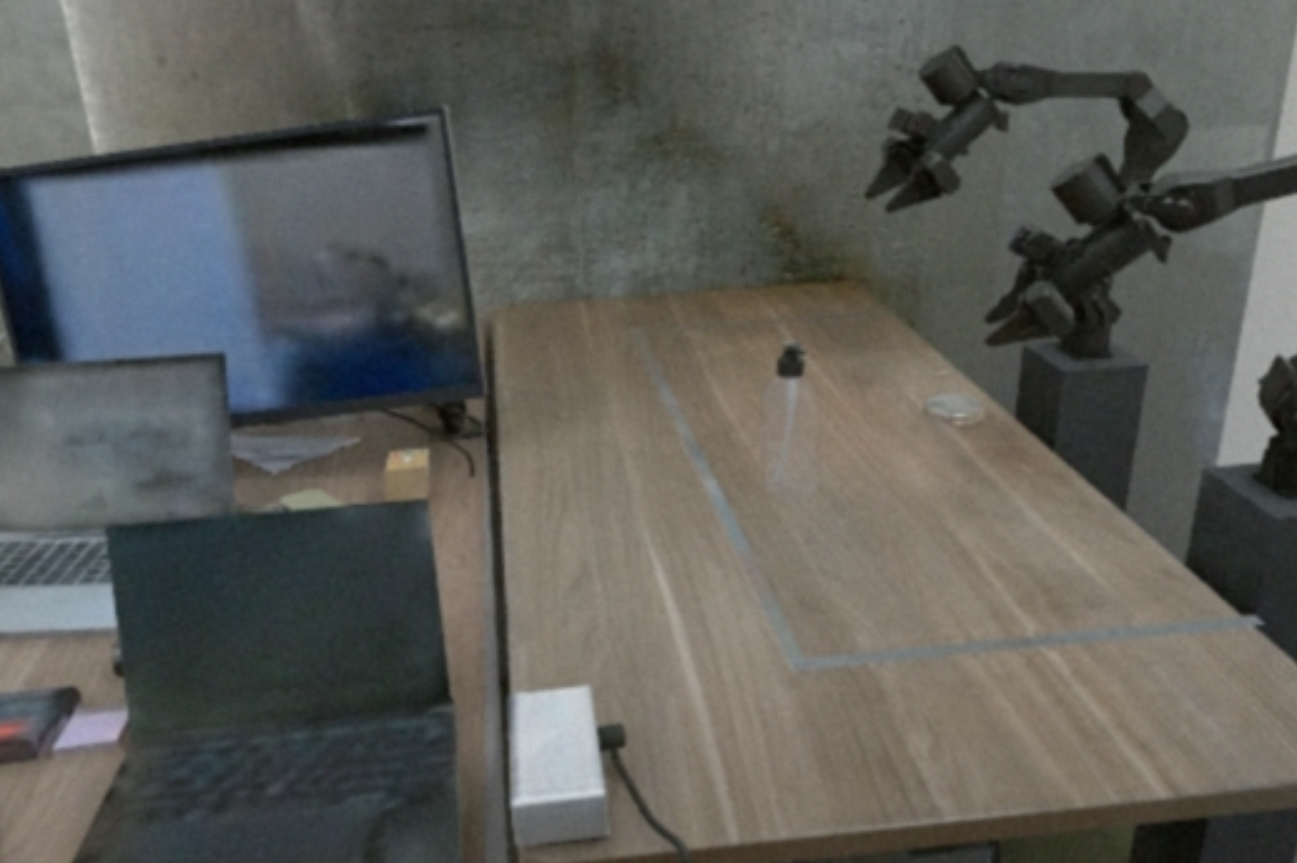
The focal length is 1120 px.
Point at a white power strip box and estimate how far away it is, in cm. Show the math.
Pixel: (563, 766)
Edge pixels: (509, 771), (601, 761)
Size in pixels = √((601 − 509)² + (771 − 761)²) = 93 px
Real size ≈ 7.2 cm
Depth = focal length × real size / size in pixels = 1120 × 7.2 / 93 = 86.7 cm
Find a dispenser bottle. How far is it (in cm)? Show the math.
Pixel: (799, 432)
Edge pixels: (790, 379), (790, 499)
Size in pixels = 499 − 379 = 120 px
Real size ≈ 14.9 cm
Depth = focal length × real size / size in pixels = 1120 × 14.9 / 120 = 139.1 cm
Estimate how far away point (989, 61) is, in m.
2.114
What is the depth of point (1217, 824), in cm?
147.3
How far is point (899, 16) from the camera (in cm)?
206.5
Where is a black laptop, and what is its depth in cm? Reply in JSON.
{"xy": [209, 799], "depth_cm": 95.4}
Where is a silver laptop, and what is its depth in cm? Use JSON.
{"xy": [28, 425], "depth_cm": 142.1}
